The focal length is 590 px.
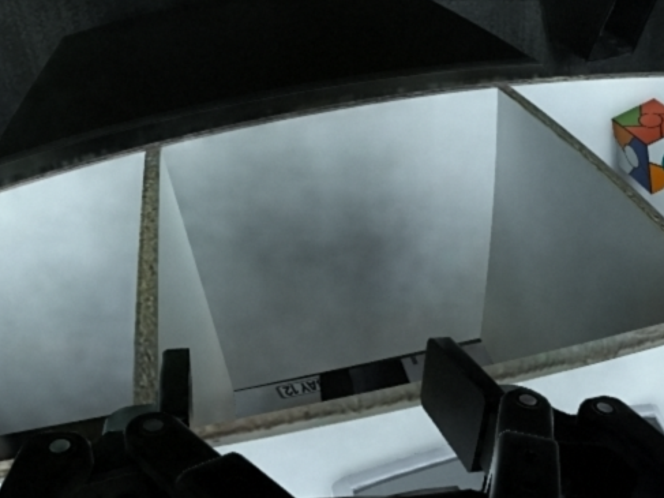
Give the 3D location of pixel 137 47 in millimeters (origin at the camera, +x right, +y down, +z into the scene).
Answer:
(-224, -252, 671)

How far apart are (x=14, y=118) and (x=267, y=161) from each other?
27.6cm

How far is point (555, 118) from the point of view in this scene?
1.722ft

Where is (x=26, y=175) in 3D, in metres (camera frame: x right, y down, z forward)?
(-0.253, -0.070, 0.454)

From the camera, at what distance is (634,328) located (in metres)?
0.358

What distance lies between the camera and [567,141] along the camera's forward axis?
16.08 inches

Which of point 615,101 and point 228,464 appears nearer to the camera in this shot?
point 228,464

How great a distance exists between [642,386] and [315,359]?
409 mm

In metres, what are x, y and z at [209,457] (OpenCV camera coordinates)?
(-0.021, 0.037, 0.098)

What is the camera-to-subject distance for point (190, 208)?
0.495 meters

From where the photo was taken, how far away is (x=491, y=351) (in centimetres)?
63.7

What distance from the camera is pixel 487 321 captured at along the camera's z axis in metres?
0.637

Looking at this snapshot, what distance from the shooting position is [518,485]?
0.291ft

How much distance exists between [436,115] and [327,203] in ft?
0.405

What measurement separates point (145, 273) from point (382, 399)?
15.8cm

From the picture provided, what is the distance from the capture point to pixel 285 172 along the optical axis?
49.8cm

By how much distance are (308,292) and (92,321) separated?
0.698 feet

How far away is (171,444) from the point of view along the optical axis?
4.01 inches

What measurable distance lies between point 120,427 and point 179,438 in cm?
2.0
